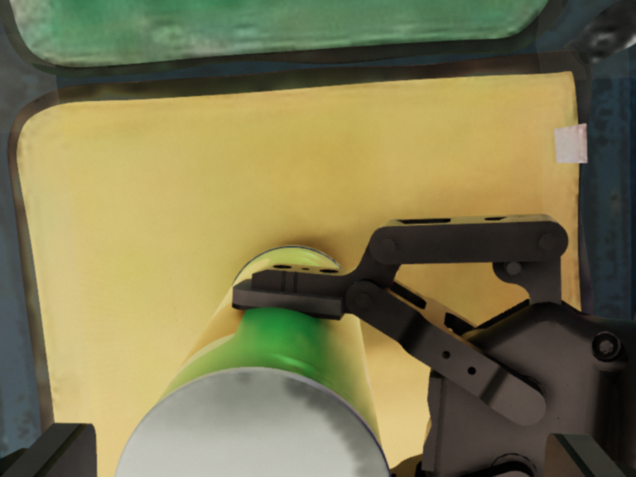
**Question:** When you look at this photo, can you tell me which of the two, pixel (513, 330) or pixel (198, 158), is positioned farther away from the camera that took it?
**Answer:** pixel (198, 158)

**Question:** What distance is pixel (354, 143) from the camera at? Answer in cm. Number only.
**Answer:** 39.1

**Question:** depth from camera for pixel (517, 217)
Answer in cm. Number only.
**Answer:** 24.0

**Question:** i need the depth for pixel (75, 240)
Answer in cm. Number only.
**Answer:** 39.9

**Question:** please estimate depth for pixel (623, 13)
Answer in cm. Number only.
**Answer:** 38.1

